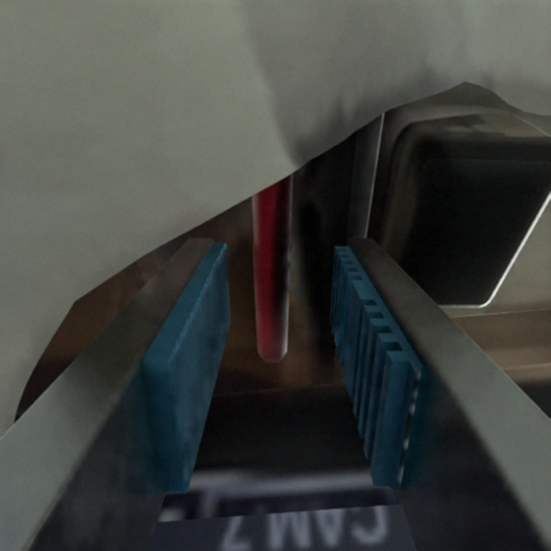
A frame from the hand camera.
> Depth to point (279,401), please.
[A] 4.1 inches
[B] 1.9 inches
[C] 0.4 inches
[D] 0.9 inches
A
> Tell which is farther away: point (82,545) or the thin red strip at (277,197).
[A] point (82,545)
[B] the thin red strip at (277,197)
B
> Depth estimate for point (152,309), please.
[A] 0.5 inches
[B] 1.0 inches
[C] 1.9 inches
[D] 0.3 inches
C
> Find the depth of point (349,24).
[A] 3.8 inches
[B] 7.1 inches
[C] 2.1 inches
C
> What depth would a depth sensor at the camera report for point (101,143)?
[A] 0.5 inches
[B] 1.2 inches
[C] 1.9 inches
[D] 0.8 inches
C
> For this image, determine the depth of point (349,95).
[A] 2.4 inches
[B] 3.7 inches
A
